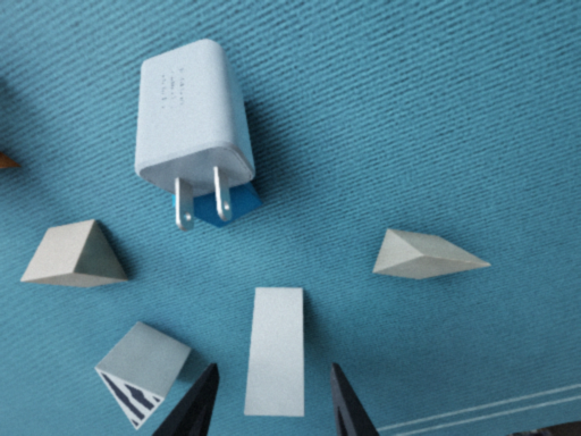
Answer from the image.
### Say which is nearer to the lens: the white charger at [207, 97] or the white prism at [268, 394].
A) the white charger B) the white prism
A

### Need depth of the triangular prism at [58, 257] from the camera.
A) 49 mm B) 90 mm
B

### Say which is nearer to the lens: the point at [268, 293] or the point at [205, 218].
A) the point at [268, 293] B) the point at [205, 218]
B

### Measure how far the triangular prism at [58, 257] and the white charger at [207, 97] are from each other.
A) 58 mm B) 114 mm
B

### Find the distance between the beige wedge at [402, 245] and the camera.
A) 41 mm B) 84 mm C) 20 mm D) 172 mm
B

### How far off is the point at [48, 266] from whoever took this picture?
A) 89 mm B) 47 mm
A

### How far from the camera would you say the point at [337, 392] is?
A) 166 mm B) 40 mm C) 81 mm
C

